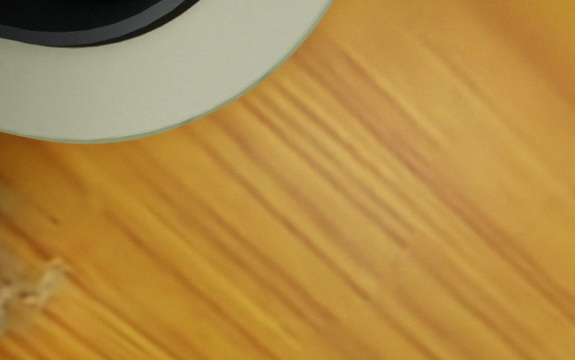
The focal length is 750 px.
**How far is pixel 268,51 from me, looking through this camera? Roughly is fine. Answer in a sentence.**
The z-distance from the camera to pixel 268,51 is 14 centimetres.

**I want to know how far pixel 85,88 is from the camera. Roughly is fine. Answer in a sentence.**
The depth at pixel 85,88 is 14 centimetres.

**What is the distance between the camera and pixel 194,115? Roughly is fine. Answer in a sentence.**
The depth of pixel 194,115 is 14 centimetres.

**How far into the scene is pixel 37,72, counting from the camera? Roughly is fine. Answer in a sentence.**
Pixel 37,72 sits 14 centimetres from the camera.

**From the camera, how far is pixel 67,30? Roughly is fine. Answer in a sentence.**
Pixel 67,30 is at a depth of 14 centimetres.

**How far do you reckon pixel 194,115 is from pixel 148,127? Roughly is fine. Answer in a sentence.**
Going straight from pixel 194,115 to pixel 148,127 covers 1 centimetre.

